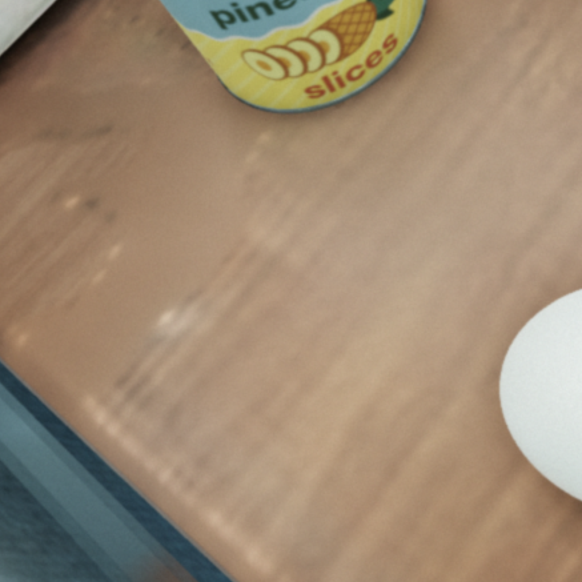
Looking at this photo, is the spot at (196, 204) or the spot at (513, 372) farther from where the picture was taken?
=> spot at (196, 204)
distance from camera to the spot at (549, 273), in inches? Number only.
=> 8.7
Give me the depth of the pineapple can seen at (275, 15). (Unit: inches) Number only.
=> 9.2
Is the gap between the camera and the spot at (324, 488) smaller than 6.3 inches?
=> no
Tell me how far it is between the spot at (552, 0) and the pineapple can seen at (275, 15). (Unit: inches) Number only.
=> 2.9
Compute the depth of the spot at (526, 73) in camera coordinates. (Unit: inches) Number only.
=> 9.6
